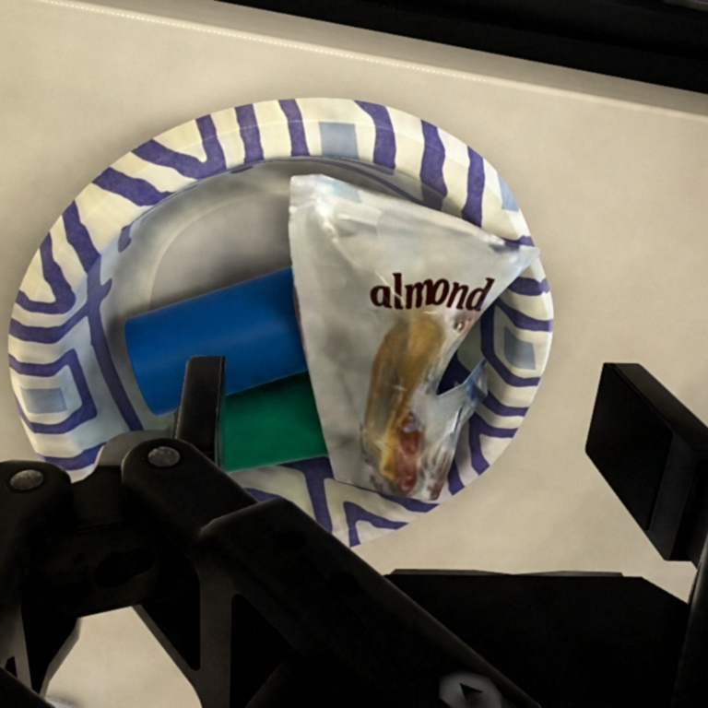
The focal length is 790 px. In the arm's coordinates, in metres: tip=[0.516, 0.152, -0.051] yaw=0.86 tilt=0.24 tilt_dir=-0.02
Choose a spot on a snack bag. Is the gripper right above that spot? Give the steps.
Snack bag: pixel (380, 267)
Where the gripper would land: (355, 299)
Gap right in the picture ≈ 0.005 m
Gap up in the picture ≈ 0.010 m
Picture right, in the arm's axes = (cos(yaw), sin(yaw)) = (cos(0.86), sin(0.86)) = (0.652, 0.758)
Picture up, in the arm's axes = (-sin(yaw), cos(yaw)) = (-0.758, 0.652)
Move = gap right × picture right + gap up × picture up = 0.005 × (0.652, 0.758) + 0.010 × (-0.758, 0.652) = (-0.004, 0.010) m
Target = tip + move = (0.516, 0.152) + (-0.004, 0.010) = (0.512, 0.162) m
Distance to move = √((-0.004)² + 0.010²) = 0.011 m
Lined up (within 0.02 m)? 0.011 < 0.02, so yes
